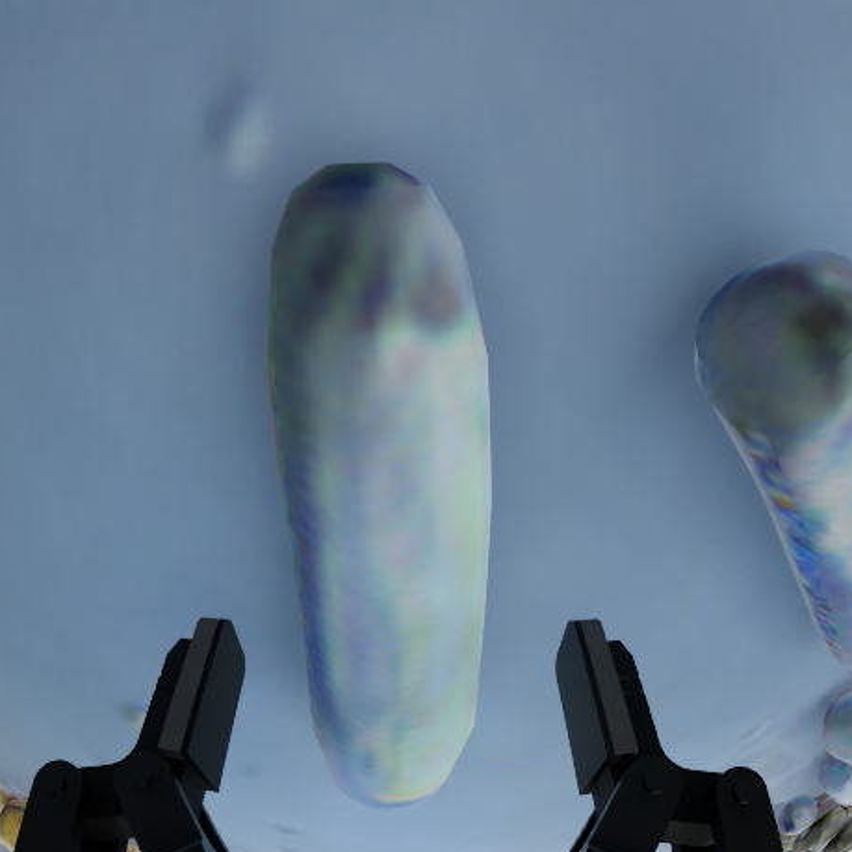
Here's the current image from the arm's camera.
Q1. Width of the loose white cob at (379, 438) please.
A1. Roughly 39 mm.

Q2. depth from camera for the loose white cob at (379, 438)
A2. Roughly 81 mm.

